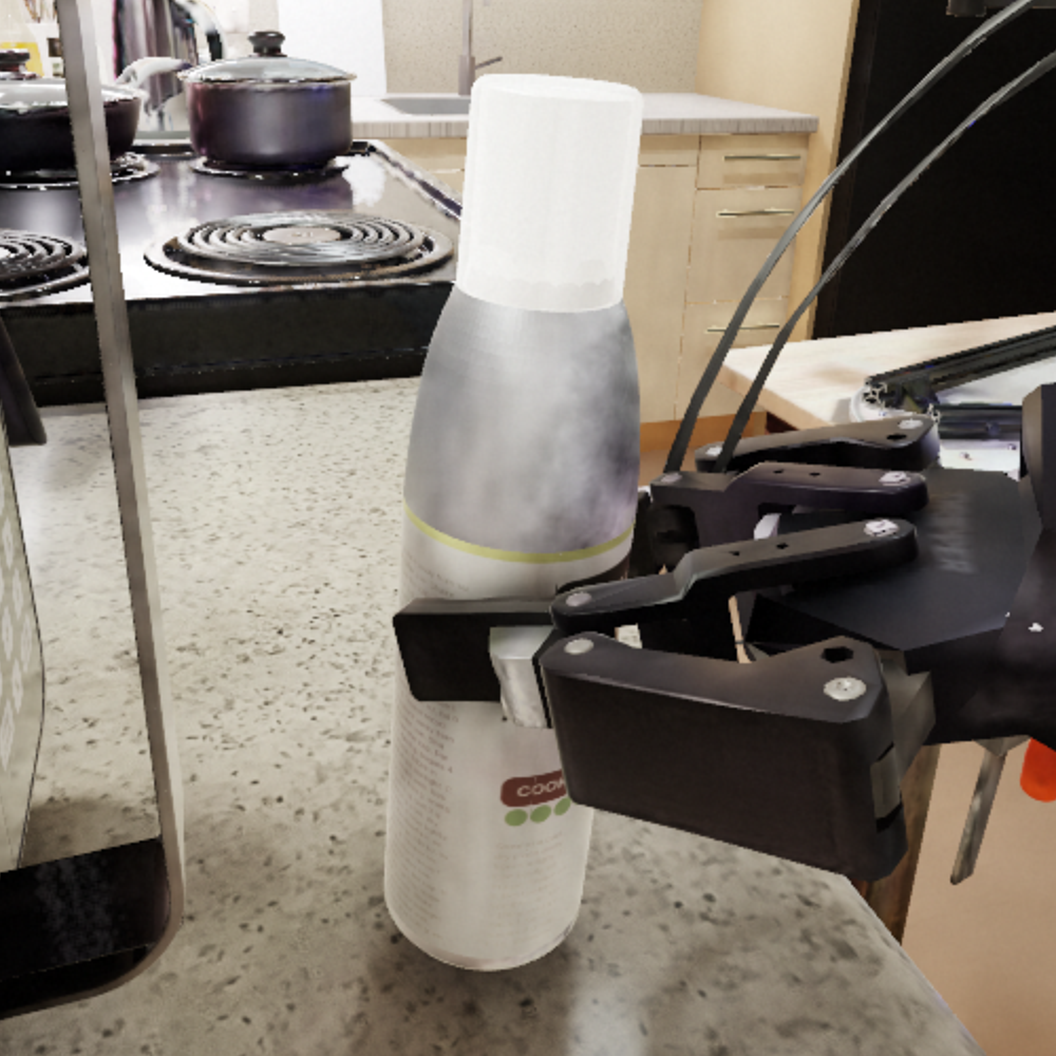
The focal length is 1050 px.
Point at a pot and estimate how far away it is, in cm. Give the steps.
Position in the image: (231, 115)
Opposite edges: (187, 121), (352, 123)
Span in pixels = √((352 − 187)² + (123 − 121)²) = 165 px
Real span ≈ 18.0 cm
Distance from the camera = focal length × real span ÷ span in pixels = 1050 × 18.0 ÷ 165 = 114.5 cm
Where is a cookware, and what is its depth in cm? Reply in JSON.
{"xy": [17, 83], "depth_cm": 107.2}
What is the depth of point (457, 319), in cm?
21.2
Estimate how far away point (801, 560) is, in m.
0.19
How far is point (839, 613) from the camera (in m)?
0.18
